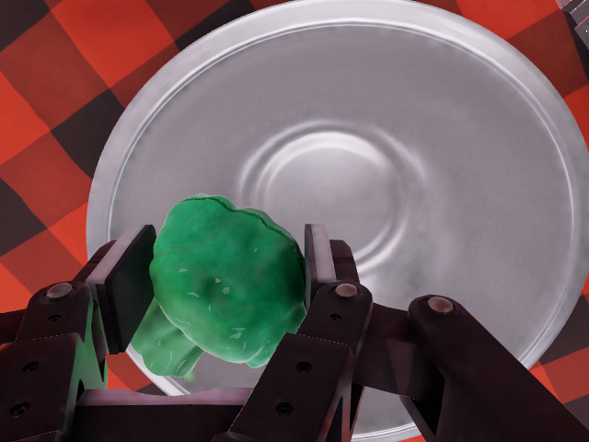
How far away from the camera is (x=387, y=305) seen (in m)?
0.254

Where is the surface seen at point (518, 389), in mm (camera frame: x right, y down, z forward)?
(37, 27, 73)

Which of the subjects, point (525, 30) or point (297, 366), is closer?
point (297, 366)

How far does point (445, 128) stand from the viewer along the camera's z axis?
20.6 cm

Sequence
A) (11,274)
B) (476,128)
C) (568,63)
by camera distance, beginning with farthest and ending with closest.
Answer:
1. (11,274)
2. (568,63)
3. (476,128)

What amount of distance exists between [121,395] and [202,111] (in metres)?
0.131

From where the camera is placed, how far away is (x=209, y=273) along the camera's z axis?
0.117 meters

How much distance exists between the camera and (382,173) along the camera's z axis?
0.237 m

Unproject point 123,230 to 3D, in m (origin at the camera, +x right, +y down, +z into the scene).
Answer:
(-0.068, 0.004, 0.177)

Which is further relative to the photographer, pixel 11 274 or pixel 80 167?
pixel 11 274

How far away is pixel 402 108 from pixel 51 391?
0.608 ft

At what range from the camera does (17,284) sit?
0.268 meters

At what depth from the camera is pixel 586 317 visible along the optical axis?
0.277 m

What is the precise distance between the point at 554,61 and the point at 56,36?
0.240 meters

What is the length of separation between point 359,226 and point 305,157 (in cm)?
5.0

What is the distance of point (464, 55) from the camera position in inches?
5.73

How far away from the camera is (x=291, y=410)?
65mm
